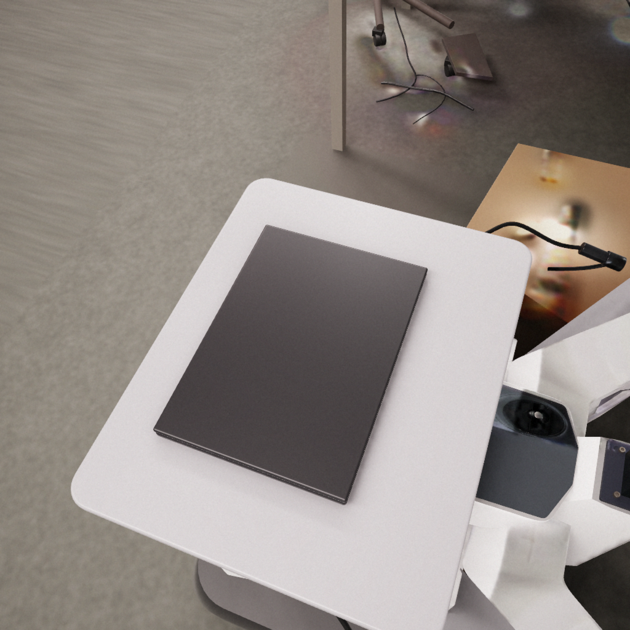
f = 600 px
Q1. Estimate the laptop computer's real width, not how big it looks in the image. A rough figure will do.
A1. 23 cm

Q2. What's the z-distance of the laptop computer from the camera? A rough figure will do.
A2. 71 cm

